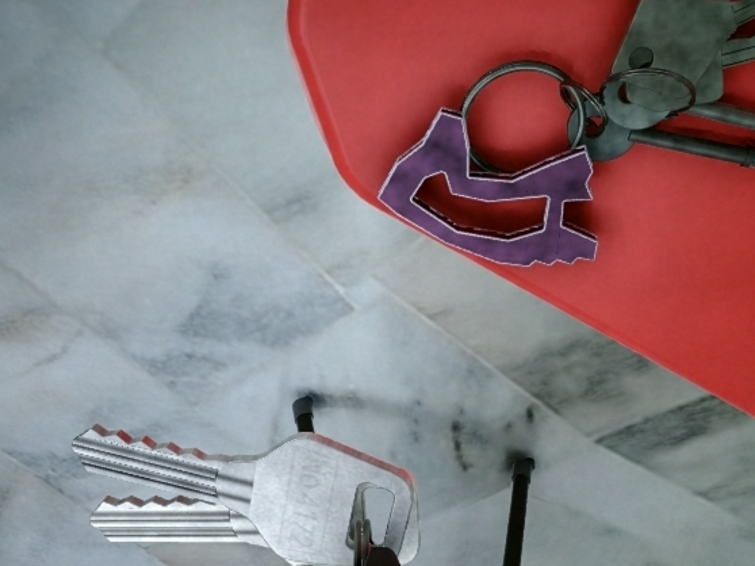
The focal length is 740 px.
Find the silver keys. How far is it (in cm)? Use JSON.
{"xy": [317, 474], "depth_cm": 10.8}
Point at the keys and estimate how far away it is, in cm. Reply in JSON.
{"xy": [682, 72], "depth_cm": 17.6}
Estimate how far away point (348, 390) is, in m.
0.889
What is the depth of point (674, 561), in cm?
104.6
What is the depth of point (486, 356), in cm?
83.8
